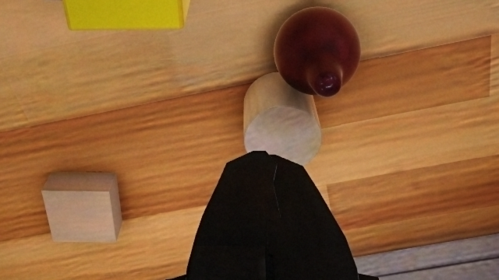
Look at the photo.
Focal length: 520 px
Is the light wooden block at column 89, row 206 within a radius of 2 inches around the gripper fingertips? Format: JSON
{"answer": false}
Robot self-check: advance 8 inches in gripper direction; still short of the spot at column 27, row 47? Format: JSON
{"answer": false}
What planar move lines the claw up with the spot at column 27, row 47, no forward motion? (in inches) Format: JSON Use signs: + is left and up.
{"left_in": 3.6, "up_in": 0.2}
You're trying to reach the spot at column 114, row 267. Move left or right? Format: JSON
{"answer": "left"}
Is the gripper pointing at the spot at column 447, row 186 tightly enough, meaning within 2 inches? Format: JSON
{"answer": false}
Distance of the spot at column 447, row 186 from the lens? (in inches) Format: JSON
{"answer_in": 9.6}
